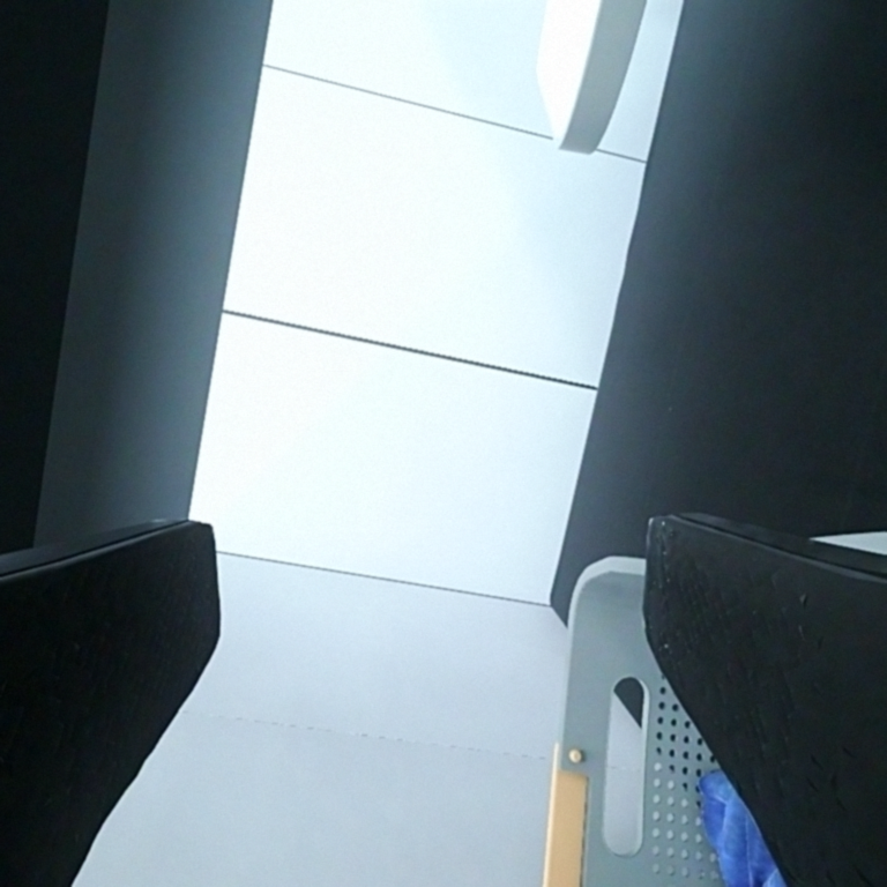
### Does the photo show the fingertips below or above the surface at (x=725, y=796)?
above

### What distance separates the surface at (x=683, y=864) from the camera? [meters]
0.407 m

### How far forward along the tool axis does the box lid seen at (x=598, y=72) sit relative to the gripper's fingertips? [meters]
0.138 m

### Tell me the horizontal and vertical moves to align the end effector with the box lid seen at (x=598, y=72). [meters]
right 0.057 m; up 0.130 m

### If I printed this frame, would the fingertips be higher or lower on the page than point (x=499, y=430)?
lower

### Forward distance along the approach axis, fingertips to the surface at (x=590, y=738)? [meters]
0.286 m

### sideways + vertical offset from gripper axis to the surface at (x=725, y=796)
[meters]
right 0.184 m; down 0.254 m

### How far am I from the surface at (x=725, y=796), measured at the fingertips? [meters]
0.398 m

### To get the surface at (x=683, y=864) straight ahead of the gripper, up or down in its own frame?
down

